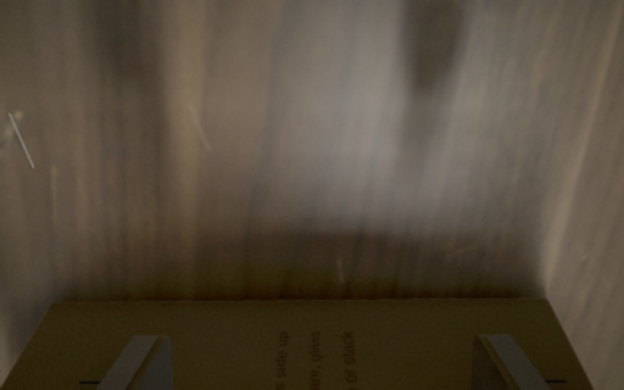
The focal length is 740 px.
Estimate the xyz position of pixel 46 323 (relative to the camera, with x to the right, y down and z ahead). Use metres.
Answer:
(-0.076, 0.037, 0.211)

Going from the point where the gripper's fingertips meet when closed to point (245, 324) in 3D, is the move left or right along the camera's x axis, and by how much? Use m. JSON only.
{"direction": "left", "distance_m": 0.021}

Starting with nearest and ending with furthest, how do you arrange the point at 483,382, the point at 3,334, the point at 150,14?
the point at 483,382 → the point at 150,14 → the point at 3,334

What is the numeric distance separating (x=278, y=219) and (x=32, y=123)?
73 millimetres

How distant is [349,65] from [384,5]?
18 mm

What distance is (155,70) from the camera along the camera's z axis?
0.194 metres

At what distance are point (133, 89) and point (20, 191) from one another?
0.152 ft

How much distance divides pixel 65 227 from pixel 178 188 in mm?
36

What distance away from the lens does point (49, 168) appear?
206mm

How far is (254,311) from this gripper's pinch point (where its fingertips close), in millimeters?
68

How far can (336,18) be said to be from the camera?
18.8 centimetres

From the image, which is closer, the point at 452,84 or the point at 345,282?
the point at 452,84

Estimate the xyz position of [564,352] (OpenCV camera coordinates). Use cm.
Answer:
(6.8, 4.2, 19.6)

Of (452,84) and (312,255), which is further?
(312,255)

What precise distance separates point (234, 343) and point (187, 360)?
1.4 centimetres

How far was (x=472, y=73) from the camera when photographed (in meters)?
0.194

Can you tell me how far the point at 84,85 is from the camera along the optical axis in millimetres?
196

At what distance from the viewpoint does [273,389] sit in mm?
185

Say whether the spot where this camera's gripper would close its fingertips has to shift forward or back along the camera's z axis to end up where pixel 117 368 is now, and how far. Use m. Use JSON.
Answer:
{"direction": "back", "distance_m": 0.020}

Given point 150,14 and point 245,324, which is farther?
point 245,324

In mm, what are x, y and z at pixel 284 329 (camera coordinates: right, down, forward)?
(-8, 38, 207)

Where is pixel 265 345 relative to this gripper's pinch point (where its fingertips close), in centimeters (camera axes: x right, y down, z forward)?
(-1.5, 0.3, 5.0)

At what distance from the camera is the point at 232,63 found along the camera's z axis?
0.193m

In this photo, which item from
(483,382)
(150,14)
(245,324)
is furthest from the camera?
(245,324)

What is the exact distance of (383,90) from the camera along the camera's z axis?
19.6 cm

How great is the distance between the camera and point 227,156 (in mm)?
204

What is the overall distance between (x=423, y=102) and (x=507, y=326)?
0.221 feet
